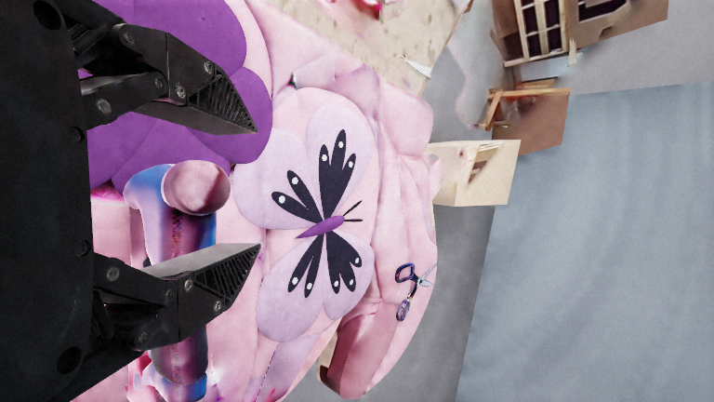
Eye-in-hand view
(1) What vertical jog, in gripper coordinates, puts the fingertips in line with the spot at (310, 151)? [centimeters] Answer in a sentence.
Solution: Shift 5.4 cm up.
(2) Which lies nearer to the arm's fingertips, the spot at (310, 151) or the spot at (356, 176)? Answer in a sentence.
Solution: The spot at (310, 151) is the closer one.
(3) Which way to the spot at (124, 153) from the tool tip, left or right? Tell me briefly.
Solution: From what I can see, left.
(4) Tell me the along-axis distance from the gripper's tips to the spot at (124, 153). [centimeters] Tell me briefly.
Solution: 7.7 cm.
